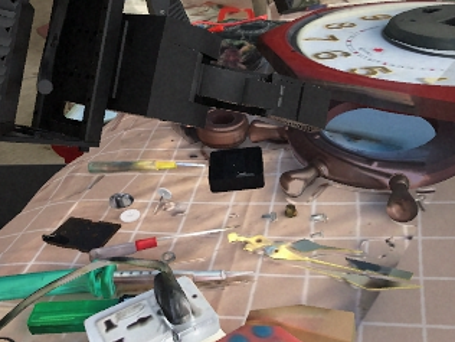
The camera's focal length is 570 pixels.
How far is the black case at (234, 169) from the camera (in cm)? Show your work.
Physical span ≈ 5.8 cm
Endpoints: (208, 172), (263, 166)
Apparent span = √((263 − 208)² + (172 − 166)²) = 55 px
Depth = focal length × physical span / apparent span = 570 × 5.8 / 55 = 60.1 cm
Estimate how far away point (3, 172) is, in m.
1.09
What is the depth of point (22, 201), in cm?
98.6
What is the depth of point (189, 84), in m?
0.31
